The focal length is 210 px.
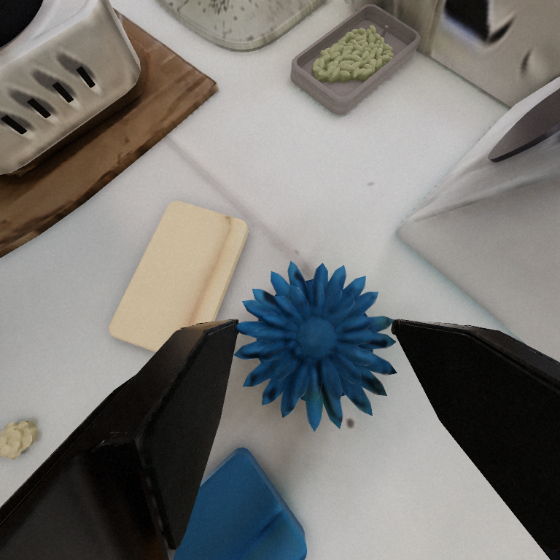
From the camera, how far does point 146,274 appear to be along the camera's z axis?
0.407ft

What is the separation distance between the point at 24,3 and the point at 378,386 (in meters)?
0.245

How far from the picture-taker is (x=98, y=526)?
0.026m

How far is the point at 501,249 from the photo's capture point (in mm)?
94

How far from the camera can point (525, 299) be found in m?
0.103

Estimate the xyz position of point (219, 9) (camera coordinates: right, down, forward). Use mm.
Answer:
(-48, -217, 166)

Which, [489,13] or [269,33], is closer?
[489,13]

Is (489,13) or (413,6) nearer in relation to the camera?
(489,13)

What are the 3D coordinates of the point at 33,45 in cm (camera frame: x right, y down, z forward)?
(-12.5, -11.9, 10.5)

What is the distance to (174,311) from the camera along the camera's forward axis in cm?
12.0

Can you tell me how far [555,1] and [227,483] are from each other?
0.321 m

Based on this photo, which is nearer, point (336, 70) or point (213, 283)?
point (213, 283)

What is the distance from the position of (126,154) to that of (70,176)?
4.0 cm

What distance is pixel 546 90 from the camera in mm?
125

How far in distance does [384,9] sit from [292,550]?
1.211 ft

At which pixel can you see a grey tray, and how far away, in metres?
[405, 41], 0.172 metres

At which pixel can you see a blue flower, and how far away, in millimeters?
(330, 337), 71 millimeters

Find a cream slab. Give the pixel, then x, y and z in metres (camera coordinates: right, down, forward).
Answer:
(192,240), at (-0.054, -0.024, 0.129)

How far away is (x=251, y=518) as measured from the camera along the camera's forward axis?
9.9 cm

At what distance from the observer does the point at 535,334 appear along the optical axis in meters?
0.114
